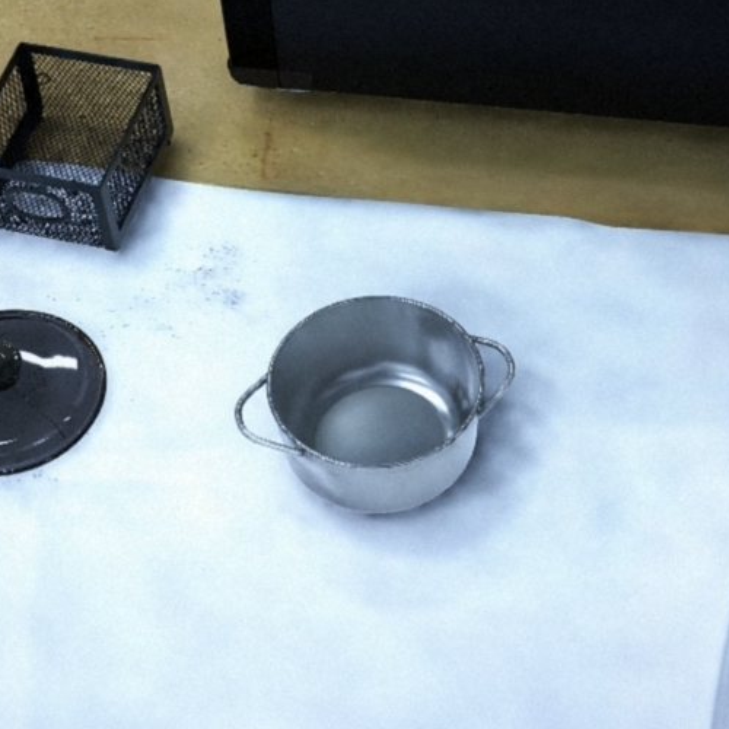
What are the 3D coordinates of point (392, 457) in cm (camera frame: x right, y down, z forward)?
(1.6, 5.3, 119.6)

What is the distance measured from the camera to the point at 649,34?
49.89 inches

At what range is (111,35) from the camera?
143.4cm

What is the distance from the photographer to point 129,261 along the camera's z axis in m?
1.302

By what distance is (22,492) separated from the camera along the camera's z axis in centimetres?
119.7

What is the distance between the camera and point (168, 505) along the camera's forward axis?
1186 millimetres

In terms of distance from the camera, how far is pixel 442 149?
1.352 meters

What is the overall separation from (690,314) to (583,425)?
106 mm

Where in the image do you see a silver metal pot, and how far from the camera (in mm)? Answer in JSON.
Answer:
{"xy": [379, 422], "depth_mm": 1212}

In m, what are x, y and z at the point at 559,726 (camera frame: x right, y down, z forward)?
(0.102, 0.190, 1.085)

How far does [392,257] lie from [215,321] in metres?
0.119

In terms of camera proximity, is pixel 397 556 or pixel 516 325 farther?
pixel 516 325

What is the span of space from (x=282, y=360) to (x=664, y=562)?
0.797 feet

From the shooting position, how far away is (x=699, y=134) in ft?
4.424

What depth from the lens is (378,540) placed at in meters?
1.165

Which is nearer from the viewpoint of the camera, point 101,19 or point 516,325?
point 516,325

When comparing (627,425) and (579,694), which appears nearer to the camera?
(579,694)

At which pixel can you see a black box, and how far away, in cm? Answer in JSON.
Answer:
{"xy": [6, 161], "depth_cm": 135.7}

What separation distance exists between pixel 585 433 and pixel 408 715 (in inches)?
8.19
